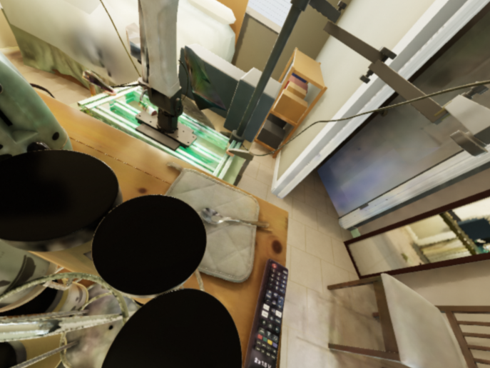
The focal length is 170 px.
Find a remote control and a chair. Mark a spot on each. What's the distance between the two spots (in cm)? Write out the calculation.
Remote control: at (268, 311), depth ≈ 27.5 cm
Chair: at (404, 337), depth ≈ 85.0 cm
Gap in the image plane ≈ 97.3 cm
Depth gap = 85.0 − 27.5 = 57.5 cm
Distance = √(gap in the image plane² + depth gap²) = √(97.3² + 57.5²) = 113.0 cm
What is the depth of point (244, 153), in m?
0.615
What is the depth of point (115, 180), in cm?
7.9
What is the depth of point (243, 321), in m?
0.278
